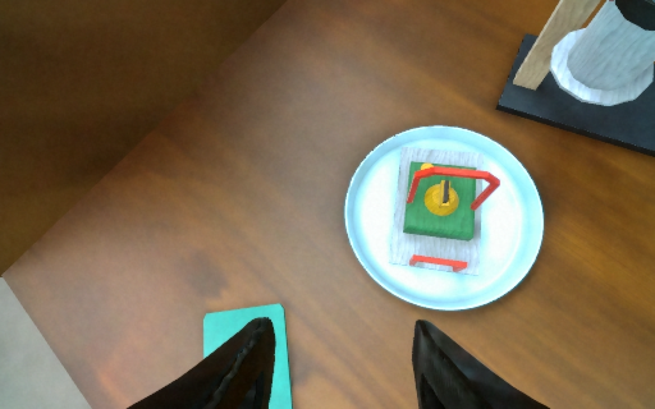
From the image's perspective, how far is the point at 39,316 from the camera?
0.38 meters

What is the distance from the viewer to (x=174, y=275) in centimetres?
37.2

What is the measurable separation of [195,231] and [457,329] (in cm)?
29.2

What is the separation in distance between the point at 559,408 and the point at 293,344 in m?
0.24

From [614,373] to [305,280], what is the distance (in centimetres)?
28.5

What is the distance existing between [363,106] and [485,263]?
218 mm

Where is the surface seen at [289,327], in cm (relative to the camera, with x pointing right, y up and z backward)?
(-3.8, -12.3, -33.9)

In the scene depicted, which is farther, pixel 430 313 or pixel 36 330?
pixel 36 330

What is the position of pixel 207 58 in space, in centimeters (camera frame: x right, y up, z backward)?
(-15.1, 18.4, -42.8)

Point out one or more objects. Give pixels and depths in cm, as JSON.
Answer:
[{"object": "green square block", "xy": [449, 206], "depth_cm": 31.6}, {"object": "light blue plate", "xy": [499, 253], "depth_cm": 33.0}]

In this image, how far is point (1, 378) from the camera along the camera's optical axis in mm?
1152

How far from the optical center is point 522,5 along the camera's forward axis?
41.4cm

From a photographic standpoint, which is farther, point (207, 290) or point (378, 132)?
point (378, 132)

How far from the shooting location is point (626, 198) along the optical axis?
0.33 meters

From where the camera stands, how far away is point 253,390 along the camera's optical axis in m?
0.08

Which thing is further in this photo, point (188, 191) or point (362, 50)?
point (362, 50)

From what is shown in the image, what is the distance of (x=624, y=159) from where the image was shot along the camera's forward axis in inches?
13.54

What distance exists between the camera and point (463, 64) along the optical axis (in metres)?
0.40
